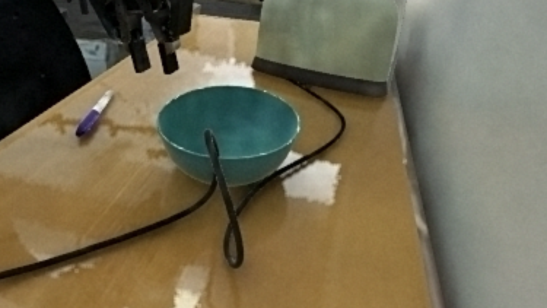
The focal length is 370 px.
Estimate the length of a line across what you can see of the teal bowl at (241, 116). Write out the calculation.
Physical span ≈ 16.1 cm
Opposite edges: (157, 129), (294, 141)
Span in the image = √((294 - 157)² + (141 - 129)²) = 138 px
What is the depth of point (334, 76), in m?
0.668
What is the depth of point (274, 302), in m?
0.316
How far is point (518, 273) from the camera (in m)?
0.276
